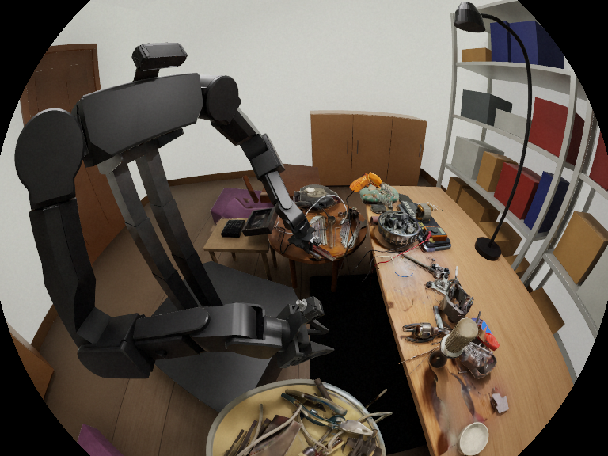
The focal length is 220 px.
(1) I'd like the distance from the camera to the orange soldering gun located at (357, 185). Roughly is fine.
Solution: It's 30 inches away.
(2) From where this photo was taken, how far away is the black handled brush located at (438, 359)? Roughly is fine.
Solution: 13 inches from the camera.
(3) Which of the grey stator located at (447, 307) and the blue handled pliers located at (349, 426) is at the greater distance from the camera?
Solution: The grey stator sits farther back.
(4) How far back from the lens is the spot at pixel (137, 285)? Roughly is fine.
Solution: 48 inches from the camera.
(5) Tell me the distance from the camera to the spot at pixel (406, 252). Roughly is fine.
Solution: About 26 inches.
